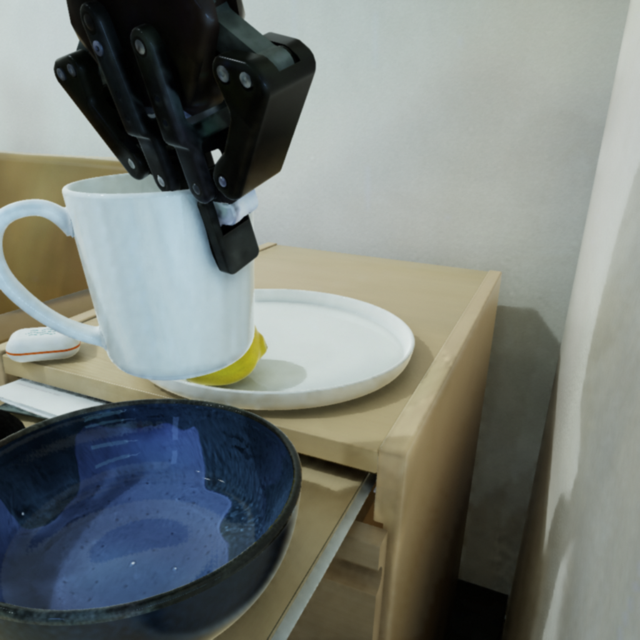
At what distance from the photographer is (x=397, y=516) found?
396 millimetres

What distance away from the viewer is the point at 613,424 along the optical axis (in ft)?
0.728

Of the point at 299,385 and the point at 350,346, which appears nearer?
the point at 299,385

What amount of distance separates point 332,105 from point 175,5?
780 millimetres

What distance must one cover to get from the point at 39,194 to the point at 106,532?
86.5 centimetres

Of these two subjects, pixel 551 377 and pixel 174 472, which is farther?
pixel 551 377

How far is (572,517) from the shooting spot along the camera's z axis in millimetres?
299

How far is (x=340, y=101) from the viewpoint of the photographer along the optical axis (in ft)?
3.006

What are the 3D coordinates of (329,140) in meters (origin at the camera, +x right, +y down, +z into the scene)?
(0.016, -0.295, 0.942)

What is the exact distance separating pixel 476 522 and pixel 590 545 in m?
0.884

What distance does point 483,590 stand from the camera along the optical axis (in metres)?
1.072

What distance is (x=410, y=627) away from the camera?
54.8 cm

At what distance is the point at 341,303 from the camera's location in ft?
2.104

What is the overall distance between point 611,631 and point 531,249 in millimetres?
774

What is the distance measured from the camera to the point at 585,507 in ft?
0.840

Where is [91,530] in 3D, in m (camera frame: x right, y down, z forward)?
(-0.136, 0.125, 0.340)

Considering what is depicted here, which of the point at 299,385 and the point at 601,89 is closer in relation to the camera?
the point at 299,385

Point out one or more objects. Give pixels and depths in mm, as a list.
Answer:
- white earbud case [59,347]: 499 mm
